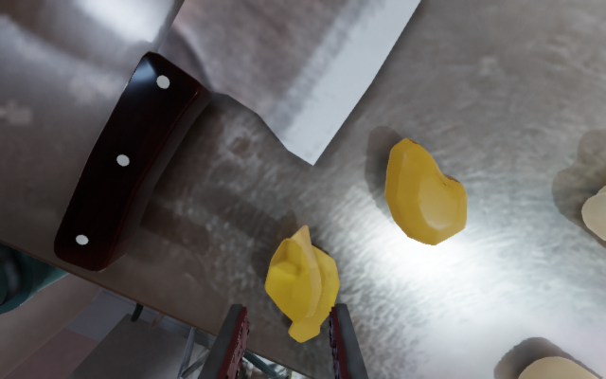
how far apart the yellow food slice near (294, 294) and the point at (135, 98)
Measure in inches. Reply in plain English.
The segment joining the yellow food slice near (294, 294) and the point at (135, 98) has a length of 5.0in.
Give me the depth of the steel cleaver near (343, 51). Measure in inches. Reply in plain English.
The z-distance from the camera to the steel cleaver near (343, 51) is 3.7in.
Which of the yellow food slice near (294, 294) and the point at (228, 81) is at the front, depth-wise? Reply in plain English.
In this photo, of the yellow food slice near (294, 294) and the point at (228, 81), the one closer to the camera is the point at (228, 81).
